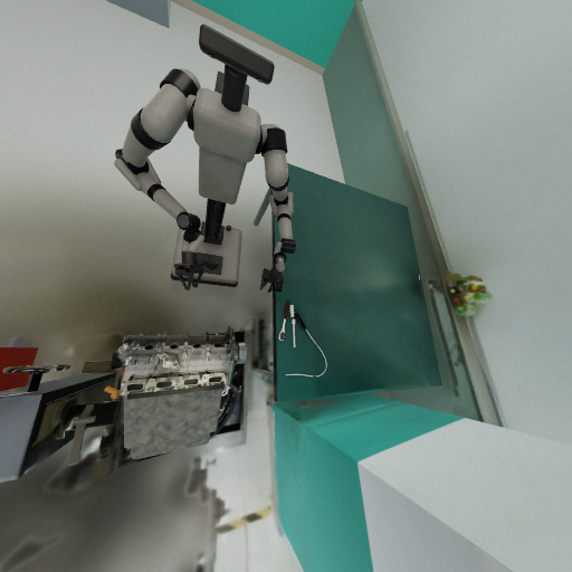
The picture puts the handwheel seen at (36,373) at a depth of 0.662 m.
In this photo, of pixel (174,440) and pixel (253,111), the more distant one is pixel (174,440).
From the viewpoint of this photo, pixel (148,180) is 0.740 m away.
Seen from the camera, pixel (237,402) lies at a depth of 1.446 m.
